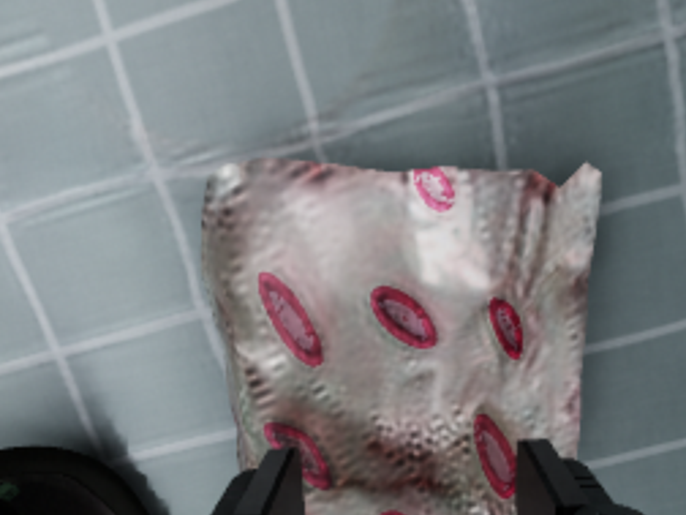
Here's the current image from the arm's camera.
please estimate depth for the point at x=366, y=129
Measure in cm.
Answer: Approximately 19.2cm
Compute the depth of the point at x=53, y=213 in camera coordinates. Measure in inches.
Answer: Approximately 7.9in
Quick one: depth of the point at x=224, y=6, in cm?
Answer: Approximately 19.3cm
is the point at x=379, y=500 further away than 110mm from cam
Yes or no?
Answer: Yes
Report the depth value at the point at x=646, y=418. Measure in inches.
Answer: Approximately 7.6in
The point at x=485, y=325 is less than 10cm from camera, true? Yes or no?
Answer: No
